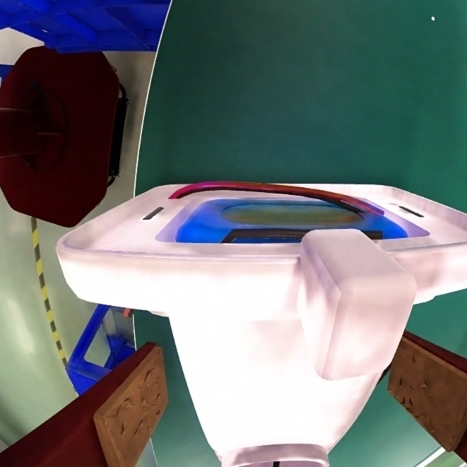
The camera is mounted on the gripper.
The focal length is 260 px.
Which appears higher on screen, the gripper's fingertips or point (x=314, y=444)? the gripper's fingertips
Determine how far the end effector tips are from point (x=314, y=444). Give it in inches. 1.8 inches
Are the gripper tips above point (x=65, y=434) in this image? yes
